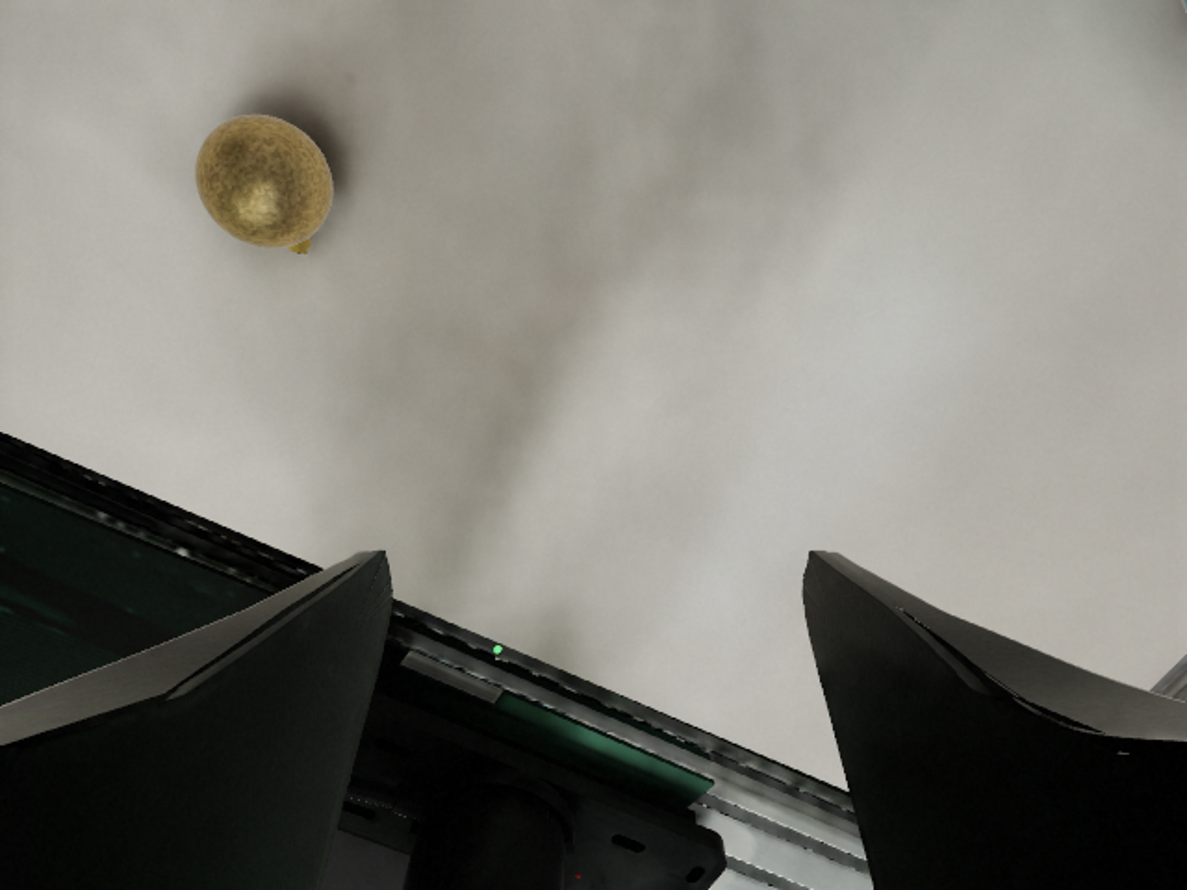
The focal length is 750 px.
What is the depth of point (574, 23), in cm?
23.2
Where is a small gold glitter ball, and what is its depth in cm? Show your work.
Location: (269, 180)
Endpoints: (235, 237), (292, 124)
Span in the image = sqrt((292 - 235)**2 + (237 - 124)**2) = 127 px
Real span ~ 3.8 cm
Depth = focal length * real span / span in the image = 750 * 3.8 / 127 = 22.4 cm
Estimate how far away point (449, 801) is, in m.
0.302
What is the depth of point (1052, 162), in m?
0.246
